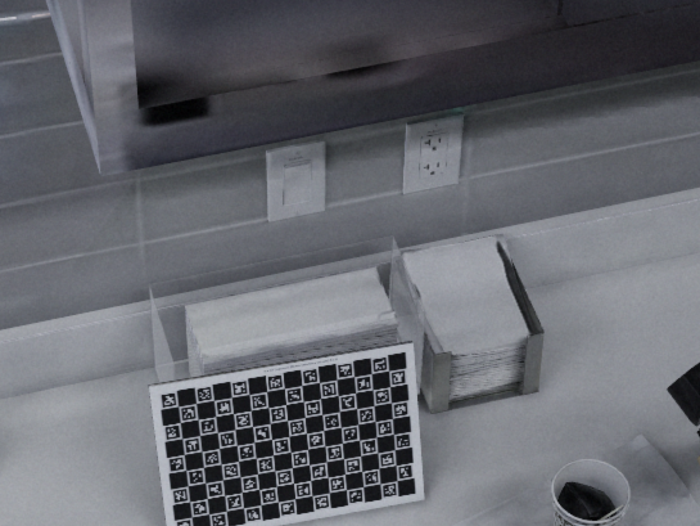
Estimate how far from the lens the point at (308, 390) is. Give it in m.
It's about 2.39 meters away.
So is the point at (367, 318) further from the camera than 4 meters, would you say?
no
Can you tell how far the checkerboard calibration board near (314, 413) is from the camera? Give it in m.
Depth: 2.40 meters.
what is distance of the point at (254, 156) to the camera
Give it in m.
The point at (254, 156) sits about 2.43 meters away.
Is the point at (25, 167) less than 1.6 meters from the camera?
no
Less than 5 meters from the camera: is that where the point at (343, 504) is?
yes
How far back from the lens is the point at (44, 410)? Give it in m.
Roughly 2.56 meters.
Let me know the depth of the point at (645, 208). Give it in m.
Maybe 2.67 meters.
